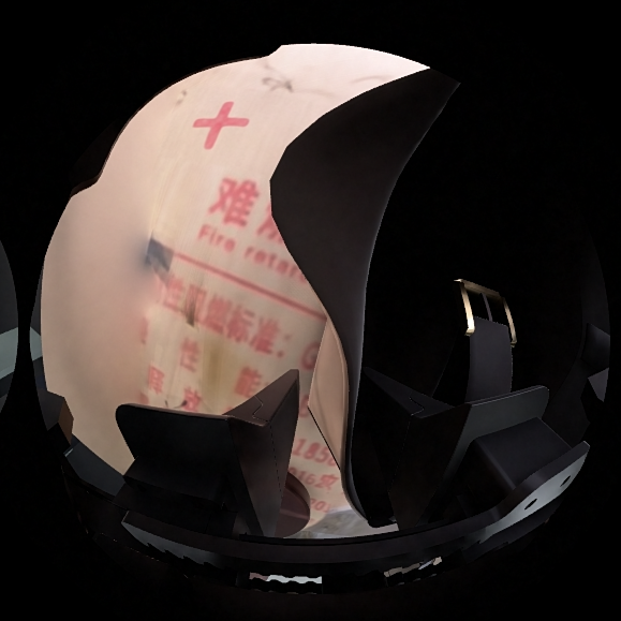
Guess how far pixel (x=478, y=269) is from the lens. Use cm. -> 17.0 centimetres
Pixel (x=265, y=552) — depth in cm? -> 2.1 centimetres
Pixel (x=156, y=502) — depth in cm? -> 3.2 centimetres
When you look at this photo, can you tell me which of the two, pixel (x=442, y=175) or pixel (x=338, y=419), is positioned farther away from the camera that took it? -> Pixel (x=442, y=175)
